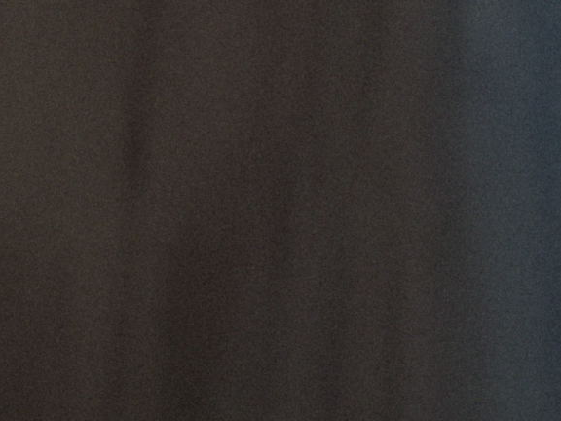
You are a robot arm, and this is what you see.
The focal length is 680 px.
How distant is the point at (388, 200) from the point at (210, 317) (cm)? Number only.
2.0

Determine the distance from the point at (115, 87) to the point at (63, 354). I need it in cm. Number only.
2.5

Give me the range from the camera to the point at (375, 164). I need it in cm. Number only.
6.2

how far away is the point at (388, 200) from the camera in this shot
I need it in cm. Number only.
6.3

